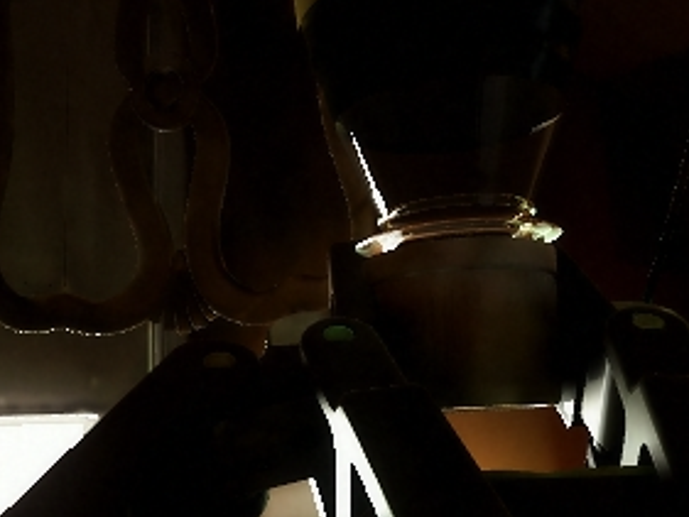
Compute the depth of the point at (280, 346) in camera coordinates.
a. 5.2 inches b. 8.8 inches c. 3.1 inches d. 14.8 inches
a
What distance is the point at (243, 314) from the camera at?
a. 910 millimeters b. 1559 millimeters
a
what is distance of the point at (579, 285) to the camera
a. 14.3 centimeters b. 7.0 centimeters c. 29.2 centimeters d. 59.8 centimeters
a
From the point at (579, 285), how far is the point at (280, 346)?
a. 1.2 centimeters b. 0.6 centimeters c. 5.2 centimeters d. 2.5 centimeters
c
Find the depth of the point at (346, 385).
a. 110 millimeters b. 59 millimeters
a
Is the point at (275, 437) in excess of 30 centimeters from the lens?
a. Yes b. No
b
